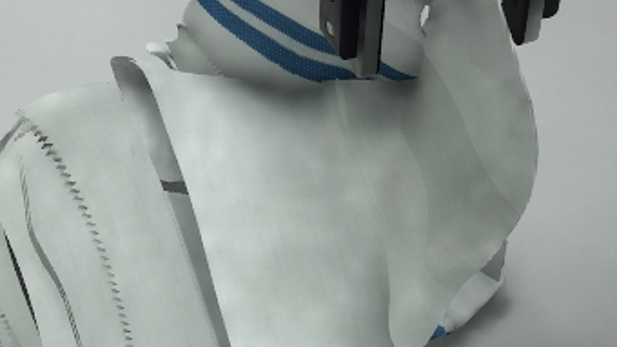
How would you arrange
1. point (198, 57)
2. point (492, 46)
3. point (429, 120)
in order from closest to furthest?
1. point (492, 46)
2. point (429, 120)
3. point (198, 57)

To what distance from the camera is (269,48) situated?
0.880 metres

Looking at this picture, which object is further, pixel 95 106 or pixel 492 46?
pixel 95 106

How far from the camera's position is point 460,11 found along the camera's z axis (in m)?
0.802

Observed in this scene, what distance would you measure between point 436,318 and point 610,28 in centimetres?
26.4

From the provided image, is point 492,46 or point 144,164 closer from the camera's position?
point 492,46

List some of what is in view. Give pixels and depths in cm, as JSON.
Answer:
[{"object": "white cloth towel", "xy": [205, 238], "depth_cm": 85.1}]

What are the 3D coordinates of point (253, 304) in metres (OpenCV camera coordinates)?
(-0.017, 0.041, 0.845)

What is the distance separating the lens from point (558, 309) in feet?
3.050

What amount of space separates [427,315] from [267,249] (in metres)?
0.068

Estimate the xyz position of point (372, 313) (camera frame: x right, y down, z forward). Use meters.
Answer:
(0.020, 0.044, 0.849)

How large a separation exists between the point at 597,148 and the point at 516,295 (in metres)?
0.084

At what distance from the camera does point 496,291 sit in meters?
0.934

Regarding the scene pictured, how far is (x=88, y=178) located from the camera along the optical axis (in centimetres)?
86.3

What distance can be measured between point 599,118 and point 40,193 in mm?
241

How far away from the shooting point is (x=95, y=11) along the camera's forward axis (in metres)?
1.033

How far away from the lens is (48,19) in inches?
40.48

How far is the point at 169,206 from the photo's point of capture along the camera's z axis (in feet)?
2.857
